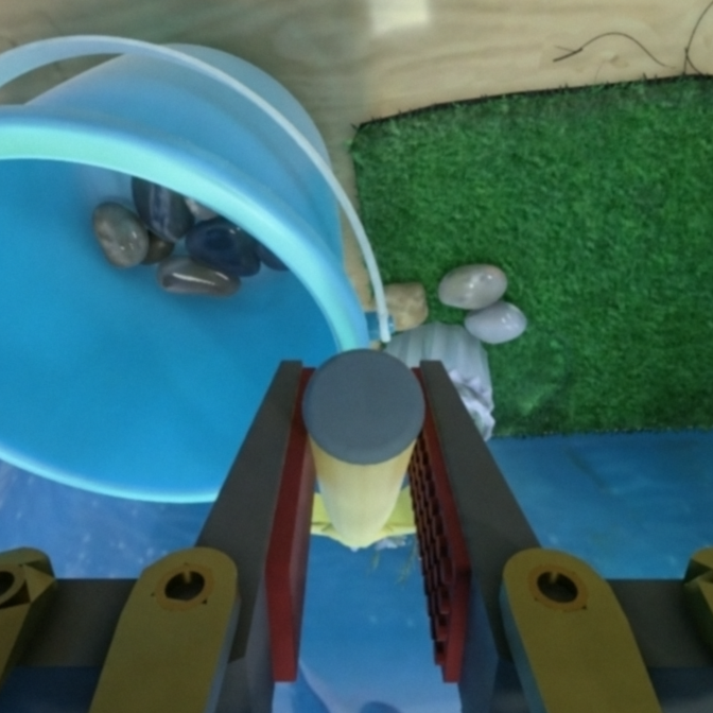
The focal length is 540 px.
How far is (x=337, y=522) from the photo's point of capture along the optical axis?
13.8 centimetres

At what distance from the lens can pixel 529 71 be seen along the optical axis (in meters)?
0.311

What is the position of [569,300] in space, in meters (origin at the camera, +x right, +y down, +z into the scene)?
(0.165, -0.043, 0.422)

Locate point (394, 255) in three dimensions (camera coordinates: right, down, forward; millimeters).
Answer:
(27, -74, 396)

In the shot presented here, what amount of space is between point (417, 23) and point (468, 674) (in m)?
0.318

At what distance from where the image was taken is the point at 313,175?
262 millimetres

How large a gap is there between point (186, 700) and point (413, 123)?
0.333 m

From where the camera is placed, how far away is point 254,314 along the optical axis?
1.284ft

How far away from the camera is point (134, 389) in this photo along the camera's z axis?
34.3cm

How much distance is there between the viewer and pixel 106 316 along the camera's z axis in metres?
0.359

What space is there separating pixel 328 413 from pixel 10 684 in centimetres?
5.0

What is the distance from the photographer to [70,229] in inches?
13.75

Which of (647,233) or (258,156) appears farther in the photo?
(647,233)

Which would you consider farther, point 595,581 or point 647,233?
point 647,233

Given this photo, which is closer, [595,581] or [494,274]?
[595,581]

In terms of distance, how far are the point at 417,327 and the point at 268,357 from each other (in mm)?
138

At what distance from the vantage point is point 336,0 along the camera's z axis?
28.8 centimetres
